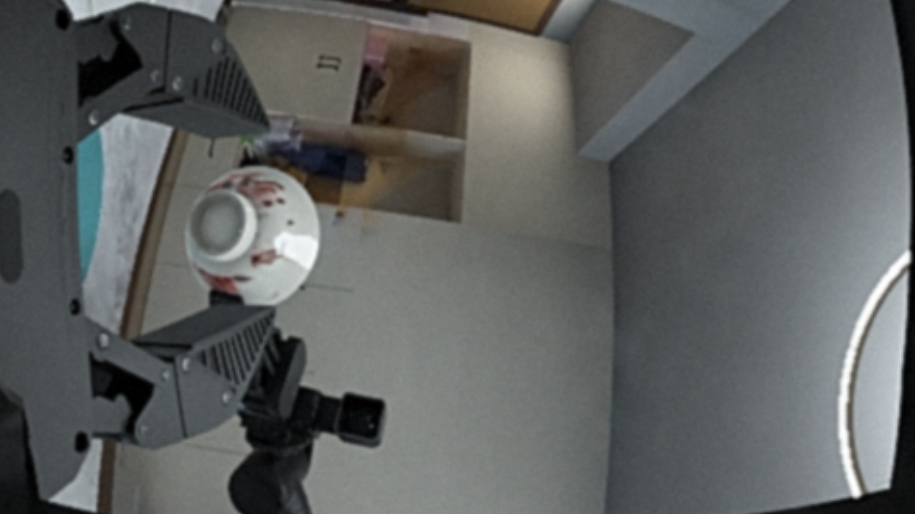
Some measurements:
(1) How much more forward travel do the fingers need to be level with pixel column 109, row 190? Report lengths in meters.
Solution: Approx. 0.269 meters.
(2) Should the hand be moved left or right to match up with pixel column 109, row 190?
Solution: Left.
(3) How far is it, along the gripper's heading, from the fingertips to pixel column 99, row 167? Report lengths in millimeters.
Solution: Approx. 187 millimeters.
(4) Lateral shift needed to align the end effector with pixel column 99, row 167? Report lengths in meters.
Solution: 0.240 meters left.
